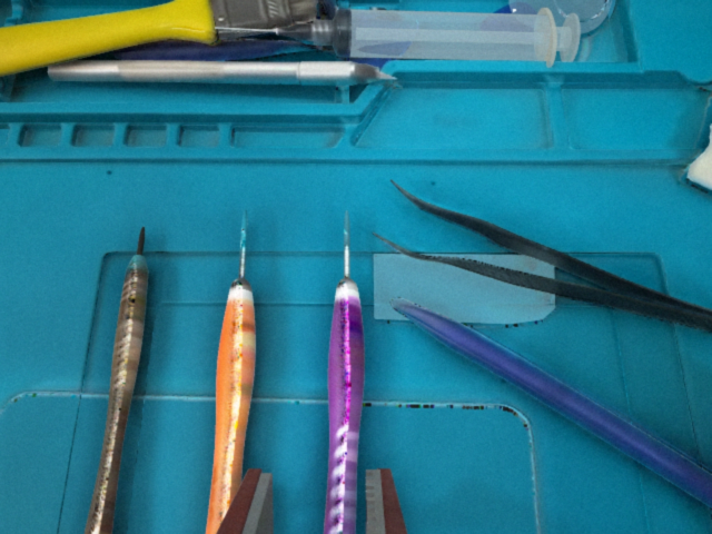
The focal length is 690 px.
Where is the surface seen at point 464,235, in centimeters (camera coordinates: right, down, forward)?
(3.8, -1.1, 24.4)

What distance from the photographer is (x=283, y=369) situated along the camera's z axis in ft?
0.73

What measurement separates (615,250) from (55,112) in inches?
8.19

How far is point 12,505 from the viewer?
206 mm

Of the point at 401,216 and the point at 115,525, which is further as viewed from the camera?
the point at 401,216

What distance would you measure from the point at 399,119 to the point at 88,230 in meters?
0.12

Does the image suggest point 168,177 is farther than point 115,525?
Yes

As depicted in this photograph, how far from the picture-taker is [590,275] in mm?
230

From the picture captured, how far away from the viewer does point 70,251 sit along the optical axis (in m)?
0.24

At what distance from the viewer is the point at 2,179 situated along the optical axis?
25.2 centimetres

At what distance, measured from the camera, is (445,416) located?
217 millimetres

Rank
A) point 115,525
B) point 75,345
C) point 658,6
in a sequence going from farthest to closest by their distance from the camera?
1. point 658,6
2. point 75,345
3. point 115,525

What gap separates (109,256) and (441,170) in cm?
12.2

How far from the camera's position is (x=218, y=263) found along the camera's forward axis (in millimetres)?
240

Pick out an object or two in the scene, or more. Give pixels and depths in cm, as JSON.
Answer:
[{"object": "clear syringe", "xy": [475, 35], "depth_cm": 25.8}, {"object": "clear plastic strip", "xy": [398, 275], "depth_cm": 23.5}, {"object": "brown screwdriver", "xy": [128, 335], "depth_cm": 21.8}, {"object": "silver craft knife", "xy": [211, 73], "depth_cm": 25.8}, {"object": "blue plastic spudger", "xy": [458, 335], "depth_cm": 22.1}, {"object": "black curved tweezers", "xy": [662, 303], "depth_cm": 22.7}]

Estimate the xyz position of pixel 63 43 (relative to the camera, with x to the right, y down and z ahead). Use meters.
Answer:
(-0.108, -0.083, 0.256)

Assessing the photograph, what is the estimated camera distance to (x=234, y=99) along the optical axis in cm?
26.7

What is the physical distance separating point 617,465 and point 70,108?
224mm
